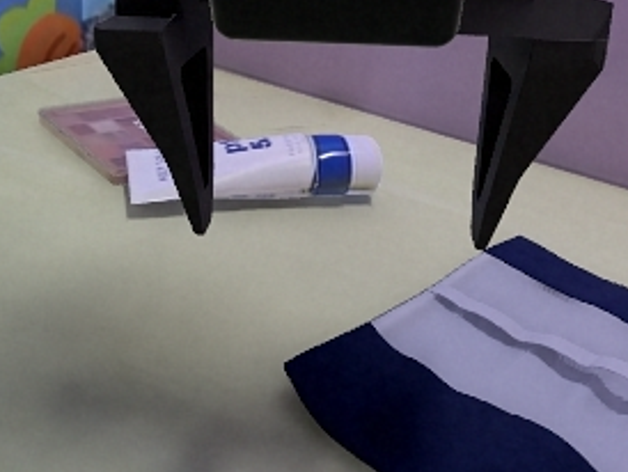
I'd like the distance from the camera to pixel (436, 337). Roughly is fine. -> 36 cm.
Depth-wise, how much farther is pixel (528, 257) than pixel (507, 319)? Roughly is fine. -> 7 cm.
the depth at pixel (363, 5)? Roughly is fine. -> 12 cm.
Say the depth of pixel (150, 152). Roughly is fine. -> 46 cm.
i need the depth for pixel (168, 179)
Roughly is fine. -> 43 cm.
